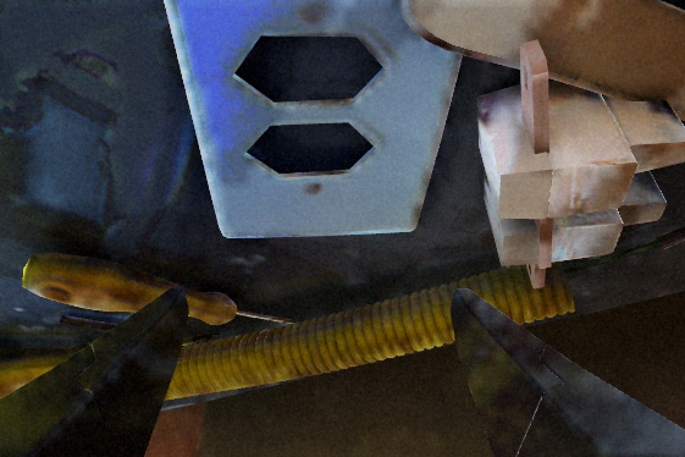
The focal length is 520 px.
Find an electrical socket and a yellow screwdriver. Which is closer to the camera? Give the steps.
Electrical socket: at (546, 203), depth: about 13.7 cm
Yellow screwdriver: at (73, 274), depth: about 19.9 cm
Comparison: 13.7 < 19.9
Closer: electrical socket
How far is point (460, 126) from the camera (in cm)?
16.0
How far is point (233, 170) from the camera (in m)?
0.16
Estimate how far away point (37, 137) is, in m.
0.16
